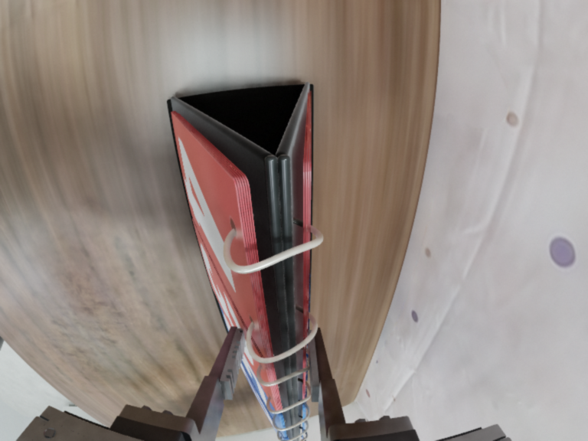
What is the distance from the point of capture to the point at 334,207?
0.904 feet

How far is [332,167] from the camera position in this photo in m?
0.252

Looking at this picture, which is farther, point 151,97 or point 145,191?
point 145,191

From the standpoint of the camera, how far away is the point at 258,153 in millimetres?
69

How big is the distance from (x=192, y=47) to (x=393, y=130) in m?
0.189

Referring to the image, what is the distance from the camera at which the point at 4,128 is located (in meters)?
0.138

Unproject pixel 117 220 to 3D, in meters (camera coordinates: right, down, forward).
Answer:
(-0.155, 0.000, 0.216)

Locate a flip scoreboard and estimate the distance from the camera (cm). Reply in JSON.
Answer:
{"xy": [259, 168], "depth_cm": 7.0}

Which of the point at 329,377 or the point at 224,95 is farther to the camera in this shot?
the point at 224,95

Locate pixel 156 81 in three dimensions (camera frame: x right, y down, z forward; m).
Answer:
(-0.099, -0.100, 0.172)

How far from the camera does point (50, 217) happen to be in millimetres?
192

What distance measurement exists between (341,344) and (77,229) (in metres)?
0.397

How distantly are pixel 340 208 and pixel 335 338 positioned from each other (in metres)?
0.234

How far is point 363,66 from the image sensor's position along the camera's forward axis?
20.8 centimetres

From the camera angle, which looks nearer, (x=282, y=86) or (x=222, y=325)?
(x=282, y=86)

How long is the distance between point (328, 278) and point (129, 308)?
23.2 centimetres

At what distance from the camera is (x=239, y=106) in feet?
0.610

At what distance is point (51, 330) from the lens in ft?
0.827
